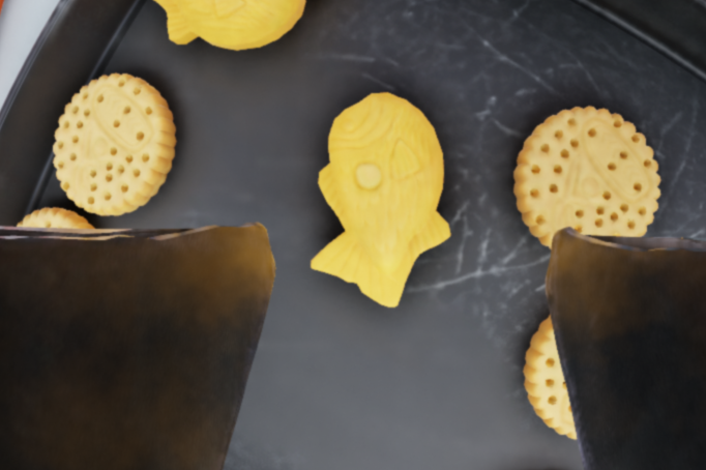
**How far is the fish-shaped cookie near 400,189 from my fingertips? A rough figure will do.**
0.05m in a straight line.

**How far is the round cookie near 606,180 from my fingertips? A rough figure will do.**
0.09m in a straight line.

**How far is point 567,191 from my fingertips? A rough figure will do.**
0.08m in a straight line.

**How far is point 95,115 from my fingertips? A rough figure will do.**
0.13m in a straight line.

